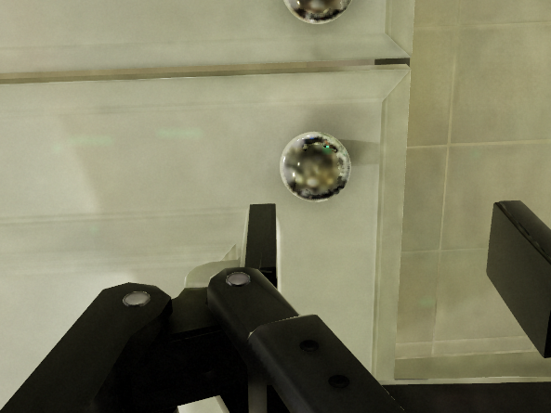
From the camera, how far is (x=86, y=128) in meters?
0.281

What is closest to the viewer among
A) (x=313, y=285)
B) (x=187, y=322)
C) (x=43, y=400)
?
(x=43, y=400)

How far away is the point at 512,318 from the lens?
0.703 meters

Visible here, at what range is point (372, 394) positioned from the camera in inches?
3.38

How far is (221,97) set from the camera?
11.08 inches

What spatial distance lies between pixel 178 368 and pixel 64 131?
0.189 meters

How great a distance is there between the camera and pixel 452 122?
61.3cm

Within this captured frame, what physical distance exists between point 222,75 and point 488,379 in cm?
20.6

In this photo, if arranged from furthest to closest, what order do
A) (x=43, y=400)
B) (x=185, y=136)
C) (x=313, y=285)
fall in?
(x=313, y=285) → (x=185, y=136) → (x=43, y=400)

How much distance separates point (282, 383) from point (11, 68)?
22.8cm

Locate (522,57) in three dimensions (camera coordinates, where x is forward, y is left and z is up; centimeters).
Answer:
(59.2, -22.2, 13.5)

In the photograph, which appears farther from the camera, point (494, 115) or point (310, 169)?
point (494, 115)

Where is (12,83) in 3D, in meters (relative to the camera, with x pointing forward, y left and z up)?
(0.277, 0.112, 0.053)

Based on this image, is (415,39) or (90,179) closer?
(90,179)

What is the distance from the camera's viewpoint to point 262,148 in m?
0.290

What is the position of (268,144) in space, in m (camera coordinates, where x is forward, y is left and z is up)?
(0.290, 0.003, 0.028)

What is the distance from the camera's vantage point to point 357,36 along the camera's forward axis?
275 millimetres

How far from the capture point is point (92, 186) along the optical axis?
291mm

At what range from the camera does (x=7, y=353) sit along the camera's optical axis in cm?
32.3

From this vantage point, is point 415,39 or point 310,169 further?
point 415,39

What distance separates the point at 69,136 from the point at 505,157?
0.466 metres

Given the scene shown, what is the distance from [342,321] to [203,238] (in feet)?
0.268

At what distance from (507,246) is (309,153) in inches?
4.91
